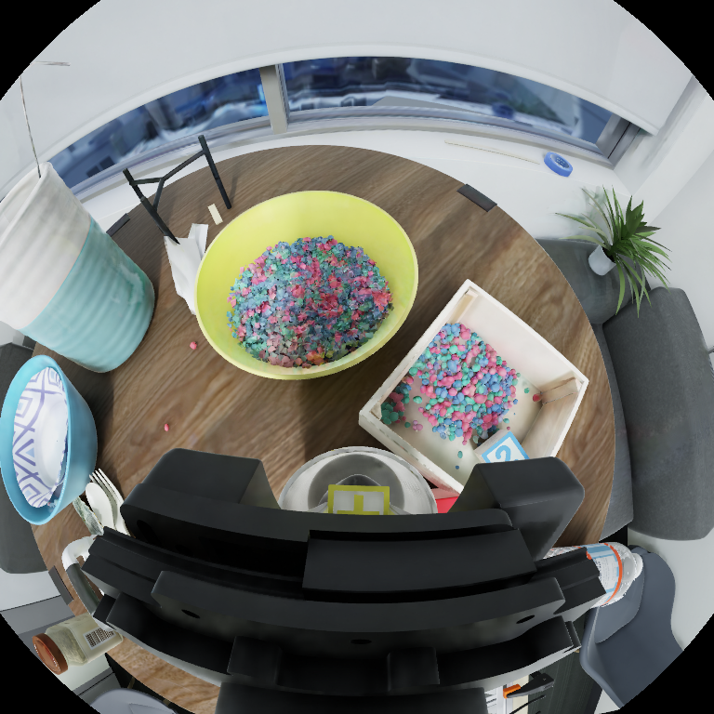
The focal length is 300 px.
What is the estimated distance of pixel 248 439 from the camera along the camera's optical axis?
0.239 m

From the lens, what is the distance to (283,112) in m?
0.601

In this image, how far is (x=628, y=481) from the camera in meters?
0.787

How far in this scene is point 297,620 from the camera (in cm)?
2.2

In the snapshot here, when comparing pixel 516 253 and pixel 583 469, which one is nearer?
pixel 583 469

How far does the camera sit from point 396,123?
0.677 metres

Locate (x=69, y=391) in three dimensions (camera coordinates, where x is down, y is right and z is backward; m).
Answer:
(0.032, -0.263, -0.186)

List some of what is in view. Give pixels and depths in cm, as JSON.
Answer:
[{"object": "yellow bowl", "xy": [401, 262], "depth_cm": 23.3}, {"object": "gravel", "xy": [316, 310], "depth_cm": 25.0}, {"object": "blue bowl", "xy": [87, 447], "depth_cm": 20.0}, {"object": "pot plant", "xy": [600, 263], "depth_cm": 79.6}, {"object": "wooden box", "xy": [551, 416], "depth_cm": 21.0}]

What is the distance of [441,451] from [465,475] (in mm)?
30

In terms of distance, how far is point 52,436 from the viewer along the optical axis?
0.205 meters

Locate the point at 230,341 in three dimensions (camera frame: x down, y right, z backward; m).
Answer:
(-0.012, -0.096, -0.216)

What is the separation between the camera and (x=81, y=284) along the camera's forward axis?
17.1 cm

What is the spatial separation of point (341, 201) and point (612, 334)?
1254 millimetres

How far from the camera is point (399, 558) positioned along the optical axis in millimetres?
31

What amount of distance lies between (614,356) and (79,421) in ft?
4.901

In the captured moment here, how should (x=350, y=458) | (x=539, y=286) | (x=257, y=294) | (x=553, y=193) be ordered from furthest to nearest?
(x=553, y=193) → (x=539, y=286) → (x=257, y=294) → (x=350, y=458)

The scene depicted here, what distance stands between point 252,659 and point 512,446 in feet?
0.726

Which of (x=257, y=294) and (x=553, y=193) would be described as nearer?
(x=257, y=294)
